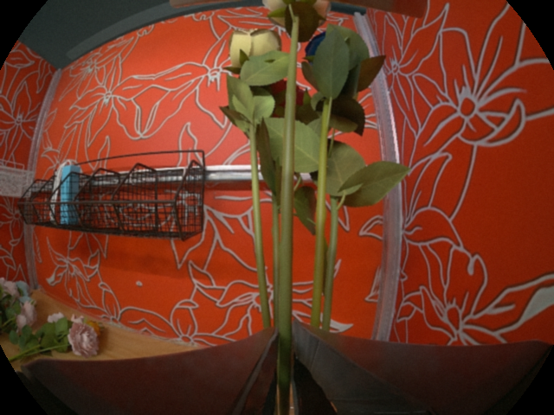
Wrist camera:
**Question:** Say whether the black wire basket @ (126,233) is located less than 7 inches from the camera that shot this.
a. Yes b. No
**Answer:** b

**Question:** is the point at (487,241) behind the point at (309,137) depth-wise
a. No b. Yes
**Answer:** b

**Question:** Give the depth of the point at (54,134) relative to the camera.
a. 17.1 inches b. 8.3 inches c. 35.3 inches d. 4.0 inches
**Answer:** a

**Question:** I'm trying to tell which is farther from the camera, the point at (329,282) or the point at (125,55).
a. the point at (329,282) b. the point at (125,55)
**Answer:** b

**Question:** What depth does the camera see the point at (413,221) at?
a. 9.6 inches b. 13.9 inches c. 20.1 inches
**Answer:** b

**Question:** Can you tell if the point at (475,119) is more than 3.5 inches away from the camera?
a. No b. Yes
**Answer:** b

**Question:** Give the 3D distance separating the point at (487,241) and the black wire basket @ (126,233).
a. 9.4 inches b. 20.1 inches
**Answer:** b

